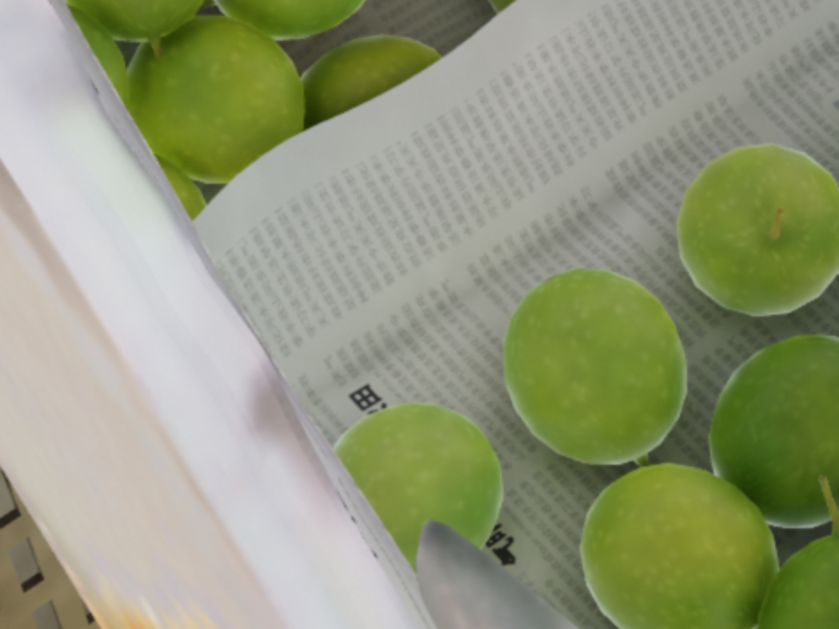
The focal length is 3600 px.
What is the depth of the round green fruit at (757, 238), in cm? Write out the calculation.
Real size ~ 5.3 cm
Opposite edges: (757, 144), (757, 316)
Size in pixels = 316 - 144 = 172 px
Depth = focal length * real size / size in pixels = 3600 * 5.3 / 172 = 110.9 cm
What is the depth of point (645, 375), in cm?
107.6
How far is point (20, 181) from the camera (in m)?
0.91
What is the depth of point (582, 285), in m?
1.08
